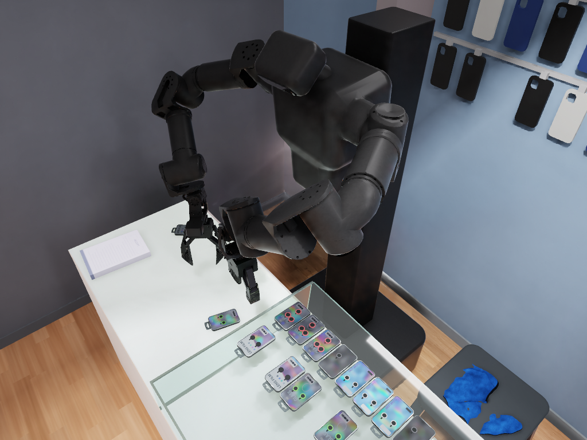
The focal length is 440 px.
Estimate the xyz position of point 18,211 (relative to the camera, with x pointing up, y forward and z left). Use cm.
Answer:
(3.6, 190.2, 118.8)

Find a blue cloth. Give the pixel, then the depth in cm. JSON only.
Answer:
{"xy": [472, 381], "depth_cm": 155.0}

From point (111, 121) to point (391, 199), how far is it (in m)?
1.30

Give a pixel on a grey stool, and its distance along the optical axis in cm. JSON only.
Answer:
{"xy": [513, 403], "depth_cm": 149.9}

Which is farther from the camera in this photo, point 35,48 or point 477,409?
point 35,48

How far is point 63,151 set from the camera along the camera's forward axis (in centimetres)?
190.0

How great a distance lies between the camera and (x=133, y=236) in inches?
64.45

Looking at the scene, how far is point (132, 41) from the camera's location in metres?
1.86

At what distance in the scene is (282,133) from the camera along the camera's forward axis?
1.19m

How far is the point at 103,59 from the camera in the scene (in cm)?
181.6

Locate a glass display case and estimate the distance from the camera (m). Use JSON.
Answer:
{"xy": [203, 381], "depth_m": 1.063}

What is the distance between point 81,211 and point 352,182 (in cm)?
173.1

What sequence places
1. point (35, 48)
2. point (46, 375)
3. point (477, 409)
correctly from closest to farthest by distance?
point (477, 409)
point (35, 48)
point (46, 375)

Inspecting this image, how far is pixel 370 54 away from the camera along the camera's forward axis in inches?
43.71

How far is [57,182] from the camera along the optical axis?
1951mm

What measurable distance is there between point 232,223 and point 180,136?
0.49 m

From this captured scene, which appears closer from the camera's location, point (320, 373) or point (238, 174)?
point (320, 373)

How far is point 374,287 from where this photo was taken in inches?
69.55

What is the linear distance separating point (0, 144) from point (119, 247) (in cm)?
66.1

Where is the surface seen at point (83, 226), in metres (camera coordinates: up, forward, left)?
(-0.032, 2.152, 1.025)

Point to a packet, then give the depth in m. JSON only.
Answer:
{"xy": [289, 319], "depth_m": 1.189}
